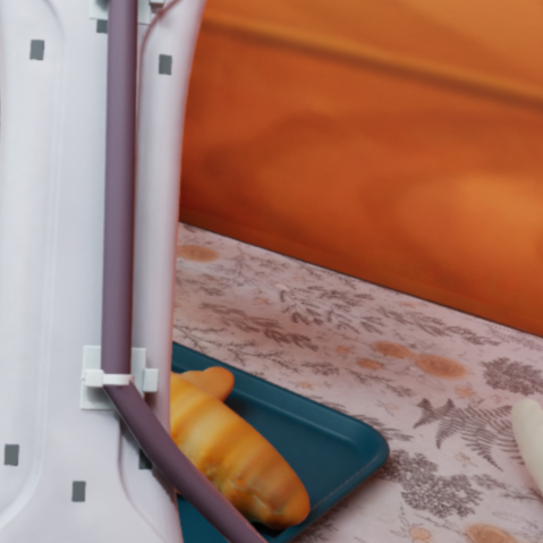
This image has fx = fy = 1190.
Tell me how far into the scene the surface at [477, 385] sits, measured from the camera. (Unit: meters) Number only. 0.895
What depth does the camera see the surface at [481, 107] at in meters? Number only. 1.034
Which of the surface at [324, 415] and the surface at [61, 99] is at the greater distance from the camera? surface at [324, 415]
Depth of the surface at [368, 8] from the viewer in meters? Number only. 1.058
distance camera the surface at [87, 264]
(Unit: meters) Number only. 0.298
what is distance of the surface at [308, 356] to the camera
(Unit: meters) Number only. 0.899
